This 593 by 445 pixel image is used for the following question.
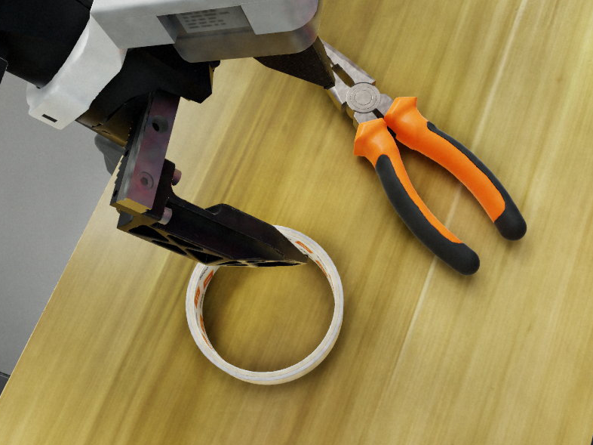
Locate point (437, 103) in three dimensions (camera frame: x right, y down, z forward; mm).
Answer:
(82, -69, 372)

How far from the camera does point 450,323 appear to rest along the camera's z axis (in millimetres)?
330

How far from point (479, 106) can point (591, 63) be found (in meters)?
0.069

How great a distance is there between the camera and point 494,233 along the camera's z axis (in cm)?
34.5

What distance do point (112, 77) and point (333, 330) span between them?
17.3 centimetres

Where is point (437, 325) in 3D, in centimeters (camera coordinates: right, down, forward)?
(7.3, 5.3, 33.0)

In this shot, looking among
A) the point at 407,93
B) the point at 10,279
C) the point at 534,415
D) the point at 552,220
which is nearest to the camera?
the point at 534,415

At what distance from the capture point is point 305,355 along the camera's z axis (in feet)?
1.079

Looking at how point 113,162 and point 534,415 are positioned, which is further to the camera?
point 113,162

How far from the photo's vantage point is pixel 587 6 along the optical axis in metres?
0.386

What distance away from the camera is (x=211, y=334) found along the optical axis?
33.5 cm

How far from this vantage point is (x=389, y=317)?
1.092 ft

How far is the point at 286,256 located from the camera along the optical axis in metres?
0.235

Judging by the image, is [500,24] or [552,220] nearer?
[552,220]

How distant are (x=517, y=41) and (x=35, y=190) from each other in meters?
0.922

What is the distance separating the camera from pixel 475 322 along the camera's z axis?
12.98 inches

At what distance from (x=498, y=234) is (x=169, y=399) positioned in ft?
0.641

